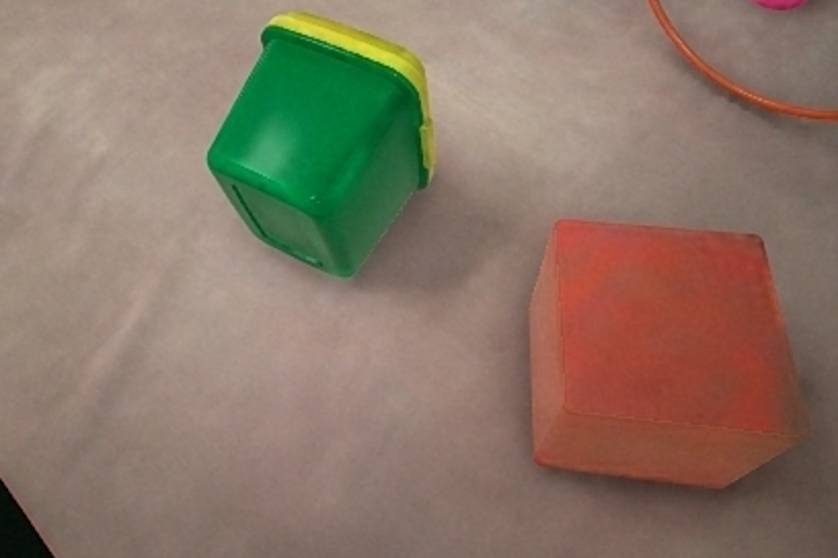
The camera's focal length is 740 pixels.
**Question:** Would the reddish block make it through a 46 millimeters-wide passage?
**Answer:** no

